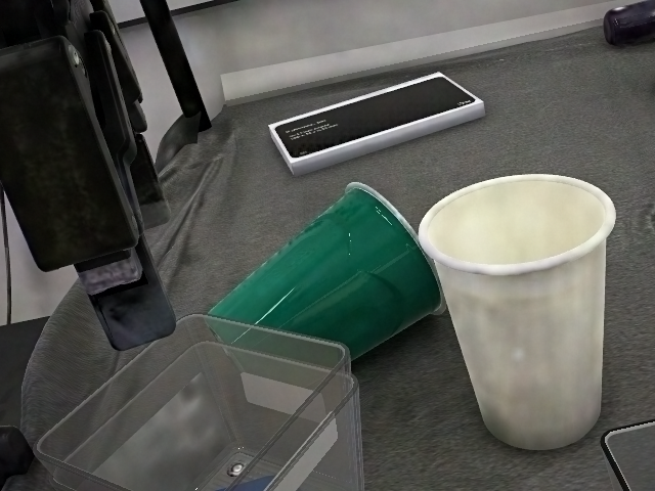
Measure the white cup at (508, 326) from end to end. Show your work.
Real span ≈ 13.2 cm
Endpoints: (500, 439), (521, 175)
Apparent span = √((521 − 500)² + (439 − 175)²) = 265 px
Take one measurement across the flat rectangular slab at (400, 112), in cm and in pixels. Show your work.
Real span ≈ 19.5 cm
Endpoints: (280, 151), (468, 91)
Apparent span = √((468 − 280)² + (151 − 91)²) = 197 px
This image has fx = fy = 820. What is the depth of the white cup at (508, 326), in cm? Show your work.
Depth = focal length × real span / apparent span = 820 × 13.2 / 265 = 40.8 cm
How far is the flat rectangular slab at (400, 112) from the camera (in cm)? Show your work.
Depth = focal length × real span / apparent span = 820 × 19.5 / 197 = 81.2 cm
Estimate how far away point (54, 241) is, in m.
0.220
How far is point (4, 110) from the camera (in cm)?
20.6
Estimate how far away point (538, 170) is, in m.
0.666
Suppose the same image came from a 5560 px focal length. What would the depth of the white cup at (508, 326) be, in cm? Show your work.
Depth = focal length × real span / apparent span = 5560 × 13.2 / 265 = 277.0 cm
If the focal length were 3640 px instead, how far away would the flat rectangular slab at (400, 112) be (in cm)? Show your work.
Depth = focal length × real span / apparent span = 3640 × 19.5 / 197 = 360.3 cm
